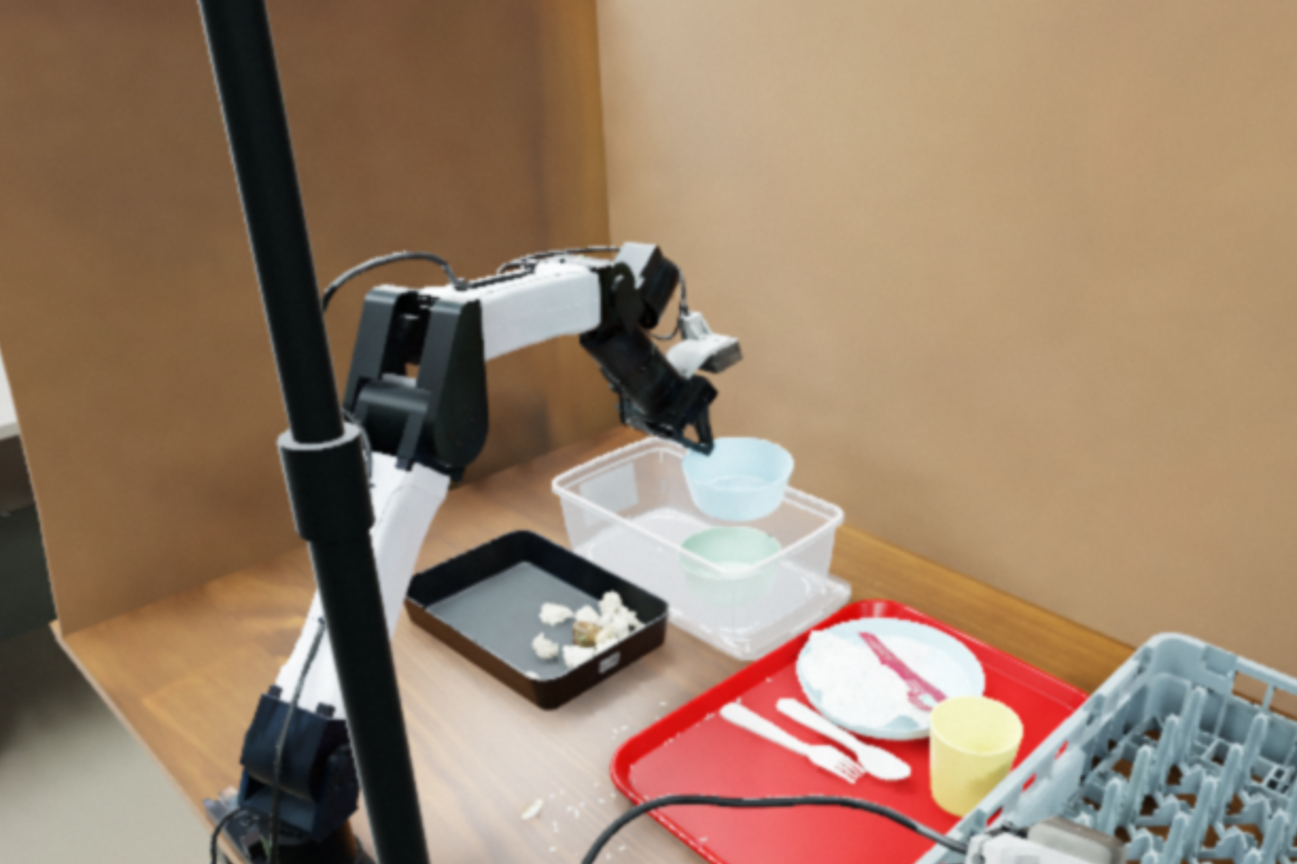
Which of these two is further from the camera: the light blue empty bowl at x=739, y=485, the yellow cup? The light blue empty bowl
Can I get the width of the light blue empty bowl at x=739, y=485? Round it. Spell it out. Eleven centimetres
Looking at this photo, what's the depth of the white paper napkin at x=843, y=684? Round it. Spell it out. One hundred one centimetres
